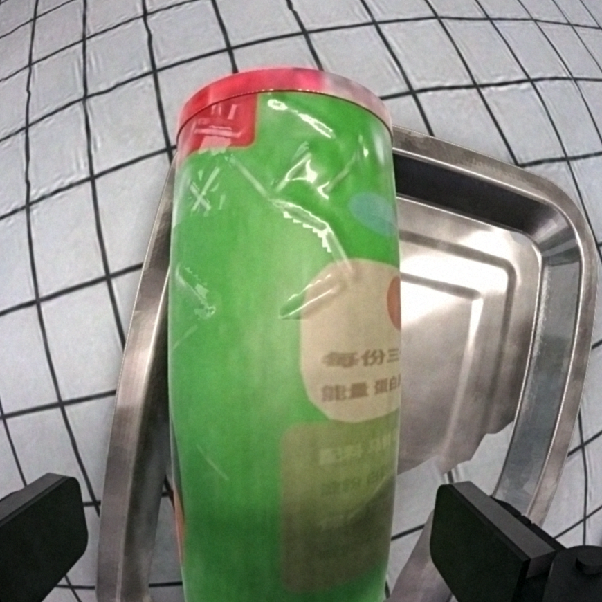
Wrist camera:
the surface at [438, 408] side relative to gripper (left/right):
Right
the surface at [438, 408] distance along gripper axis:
59 mm
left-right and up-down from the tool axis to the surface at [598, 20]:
235 mm right; 257 mm up
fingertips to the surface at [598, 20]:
354 mm
